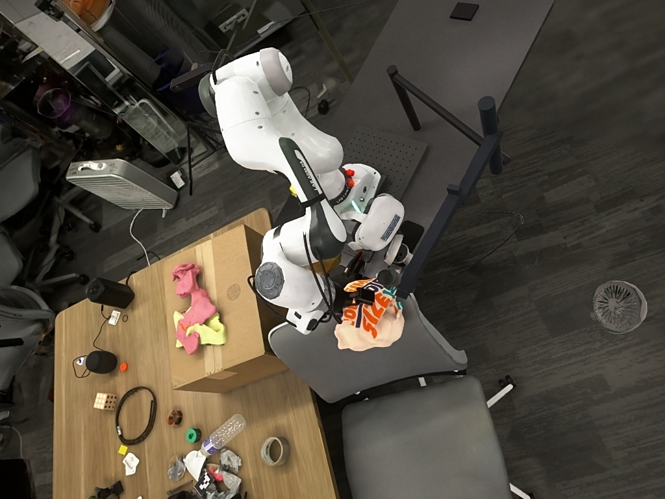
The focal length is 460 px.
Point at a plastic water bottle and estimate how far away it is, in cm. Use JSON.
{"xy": [210, 444], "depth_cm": 157.9}
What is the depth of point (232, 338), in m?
1.432
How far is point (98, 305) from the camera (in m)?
2.120
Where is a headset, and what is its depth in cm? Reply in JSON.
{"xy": [391, 216], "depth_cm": 134.6}
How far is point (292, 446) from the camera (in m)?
1.512
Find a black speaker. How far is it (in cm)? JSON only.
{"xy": [115, 296], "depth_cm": 196.3}
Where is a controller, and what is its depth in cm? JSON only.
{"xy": [399, 253], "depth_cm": 143.7}
